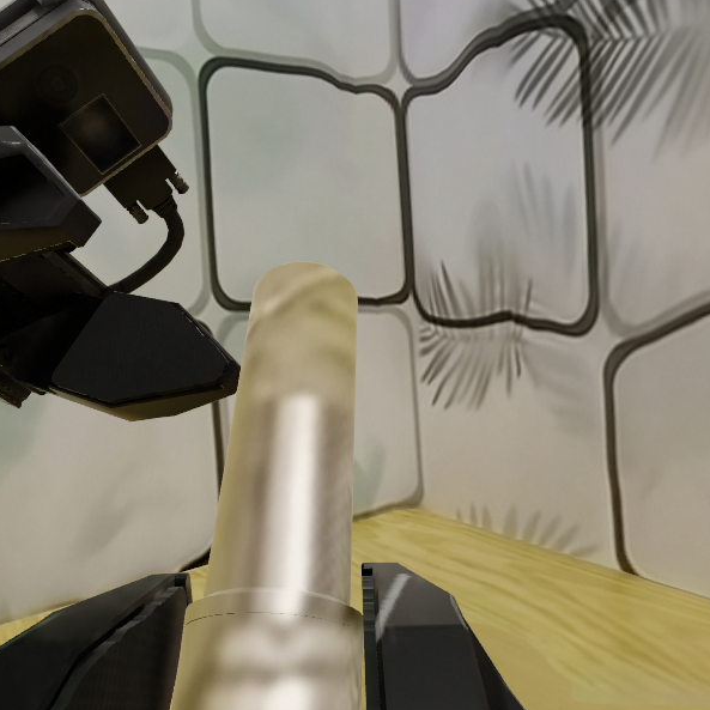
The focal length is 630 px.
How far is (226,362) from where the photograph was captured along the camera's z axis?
0.131 metres

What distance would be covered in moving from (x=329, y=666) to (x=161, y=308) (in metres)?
0.103

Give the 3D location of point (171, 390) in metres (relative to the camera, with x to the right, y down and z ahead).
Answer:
(-0.038, 0.008, 0.133)

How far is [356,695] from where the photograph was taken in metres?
0.068

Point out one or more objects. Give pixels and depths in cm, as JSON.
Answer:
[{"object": "silver lipstick", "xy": [285, 377], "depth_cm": 8.5}]

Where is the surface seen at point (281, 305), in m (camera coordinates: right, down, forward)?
(-0.011, -0.007, 0.093)

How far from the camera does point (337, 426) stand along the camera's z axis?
8.4 cm

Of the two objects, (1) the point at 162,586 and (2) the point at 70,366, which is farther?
(2) the point at 70,366

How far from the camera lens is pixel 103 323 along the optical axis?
15.5 cm

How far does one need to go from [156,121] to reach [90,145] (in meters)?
0.023

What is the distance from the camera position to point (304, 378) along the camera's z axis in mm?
85

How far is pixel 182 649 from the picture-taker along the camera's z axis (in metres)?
0.069

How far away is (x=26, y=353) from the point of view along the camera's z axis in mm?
167

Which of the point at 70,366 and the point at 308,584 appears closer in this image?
the point at 308,584

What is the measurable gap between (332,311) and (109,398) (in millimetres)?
69

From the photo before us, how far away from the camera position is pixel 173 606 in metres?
0.073

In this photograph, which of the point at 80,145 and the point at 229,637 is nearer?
the point at 229,637
